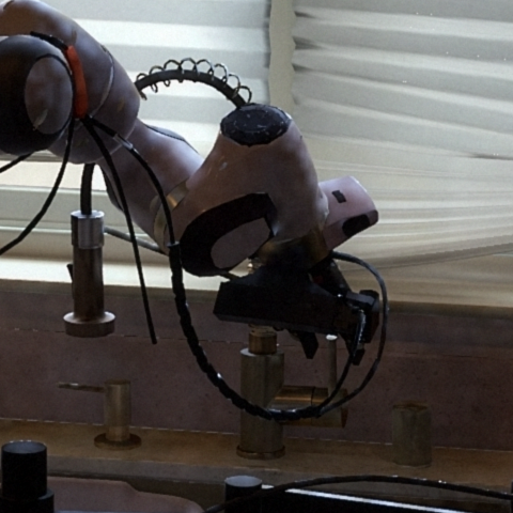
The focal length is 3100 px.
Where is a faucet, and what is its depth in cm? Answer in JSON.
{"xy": [93, 230], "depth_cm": 319.1}
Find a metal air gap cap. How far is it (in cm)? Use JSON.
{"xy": [412, 423], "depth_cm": 334.0}
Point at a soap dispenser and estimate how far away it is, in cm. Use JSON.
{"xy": [115, 410], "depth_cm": 339.8}
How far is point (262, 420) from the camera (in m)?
3.37
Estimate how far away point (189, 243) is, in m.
3.06
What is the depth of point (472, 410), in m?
3.42
